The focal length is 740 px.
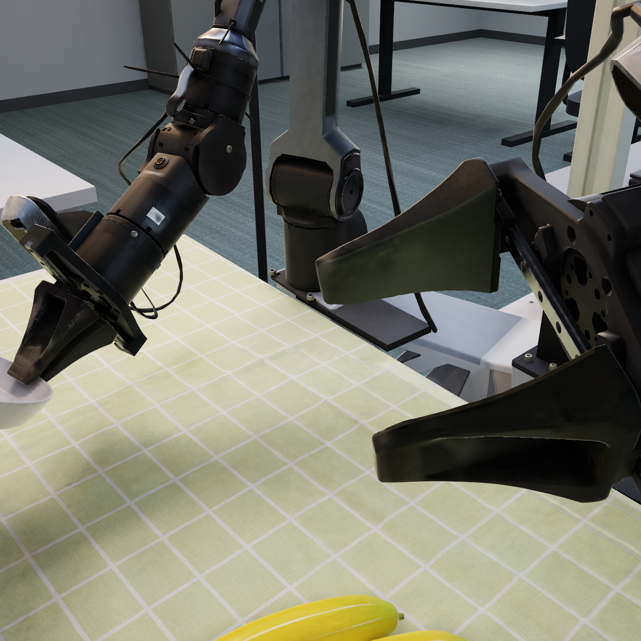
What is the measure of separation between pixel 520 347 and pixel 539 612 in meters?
0.430

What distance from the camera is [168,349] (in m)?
0.751

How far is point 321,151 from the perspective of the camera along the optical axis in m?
0.763

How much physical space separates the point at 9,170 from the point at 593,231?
1255 mm

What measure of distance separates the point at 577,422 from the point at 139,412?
1.675 ft

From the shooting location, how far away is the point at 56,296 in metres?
0.549

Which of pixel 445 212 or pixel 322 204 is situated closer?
pixel 445 212

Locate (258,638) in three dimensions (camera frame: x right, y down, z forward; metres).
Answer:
(-0.035, 0.177, 0.409)

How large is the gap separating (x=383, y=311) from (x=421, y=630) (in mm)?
408

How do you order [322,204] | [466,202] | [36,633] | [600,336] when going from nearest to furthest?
[600,336] < [466,202] < [36,633] < [322,204]

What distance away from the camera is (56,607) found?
0.472 meters

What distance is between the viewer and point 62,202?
118.5 cm

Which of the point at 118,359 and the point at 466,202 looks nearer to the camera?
the point at 466,202

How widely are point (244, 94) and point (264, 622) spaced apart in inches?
16.15

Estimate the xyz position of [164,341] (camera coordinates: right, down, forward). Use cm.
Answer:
(-16.3, 2.2, 76.6)

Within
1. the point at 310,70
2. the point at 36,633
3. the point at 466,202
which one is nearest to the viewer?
the point at 466,202

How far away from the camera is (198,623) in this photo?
46.0 cm

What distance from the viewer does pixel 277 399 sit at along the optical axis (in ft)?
2.203

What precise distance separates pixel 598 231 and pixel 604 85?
394 millimetres

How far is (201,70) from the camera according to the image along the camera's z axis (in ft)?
1.948

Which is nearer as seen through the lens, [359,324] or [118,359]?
[118,359]

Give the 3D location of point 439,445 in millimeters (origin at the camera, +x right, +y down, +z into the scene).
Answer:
(35, 37, 219)

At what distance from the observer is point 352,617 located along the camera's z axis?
0.424m
